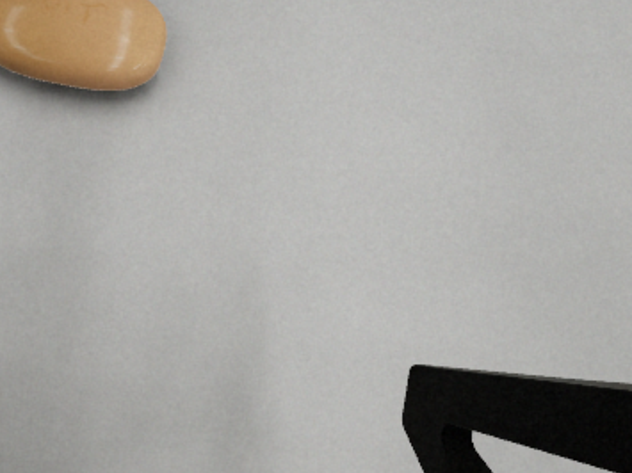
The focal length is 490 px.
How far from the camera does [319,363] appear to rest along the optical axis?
0.214 meters

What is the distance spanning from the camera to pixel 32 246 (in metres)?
0.194

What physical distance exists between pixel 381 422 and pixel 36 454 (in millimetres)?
142

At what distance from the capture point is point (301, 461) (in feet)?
0.643

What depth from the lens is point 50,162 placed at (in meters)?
0.211

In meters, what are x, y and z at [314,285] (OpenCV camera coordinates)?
(-0.003, 0.022, 0.227)

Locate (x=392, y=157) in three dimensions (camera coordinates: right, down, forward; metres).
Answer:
(0.032, -0.037, 0.265)

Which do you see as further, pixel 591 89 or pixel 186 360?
pixel 591 89

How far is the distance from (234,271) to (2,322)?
0.339 ft

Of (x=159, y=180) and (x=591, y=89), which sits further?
(x=591, y=89)

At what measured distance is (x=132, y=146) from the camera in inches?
8.92

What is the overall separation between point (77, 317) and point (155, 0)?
0.575ft

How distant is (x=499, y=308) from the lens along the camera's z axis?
0.818 ft

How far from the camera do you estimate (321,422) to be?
0.671 ft

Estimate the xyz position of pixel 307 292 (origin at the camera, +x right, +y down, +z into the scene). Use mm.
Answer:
(-6, 25, 225)

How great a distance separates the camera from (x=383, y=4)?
0.301m

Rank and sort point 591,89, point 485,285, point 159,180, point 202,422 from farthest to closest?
point 591,89, point 485,285, point 159,180, point 202,422

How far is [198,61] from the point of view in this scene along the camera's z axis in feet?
0.838

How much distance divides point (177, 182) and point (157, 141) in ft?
0.078

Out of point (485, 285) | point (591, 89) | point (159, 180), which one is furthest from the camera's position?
point (591, 89)

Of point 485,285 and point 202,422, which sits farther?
point 485,285

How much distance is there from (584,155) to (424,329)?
0.127m

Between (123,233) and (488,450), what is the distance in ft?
0.586
